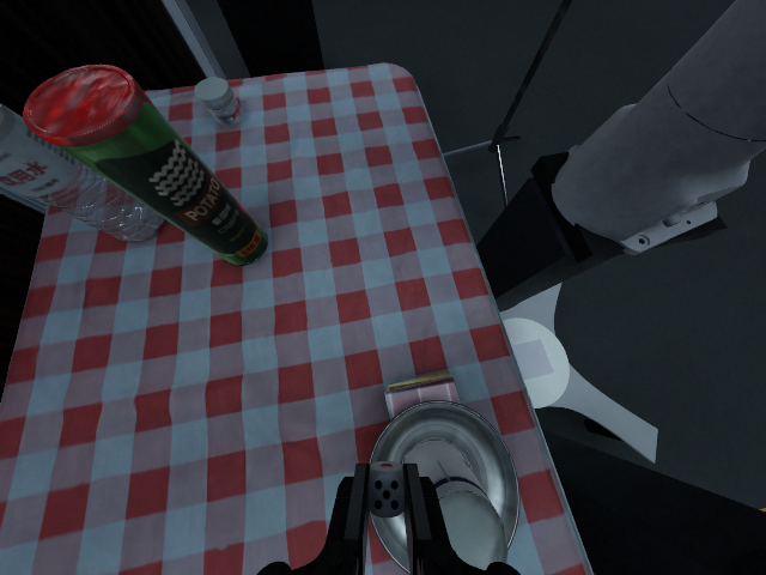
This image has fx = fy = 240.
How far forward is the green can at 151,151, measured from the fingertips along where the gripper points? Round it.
Still 8 centimeters.
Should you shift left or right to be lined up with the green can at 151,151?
Left.
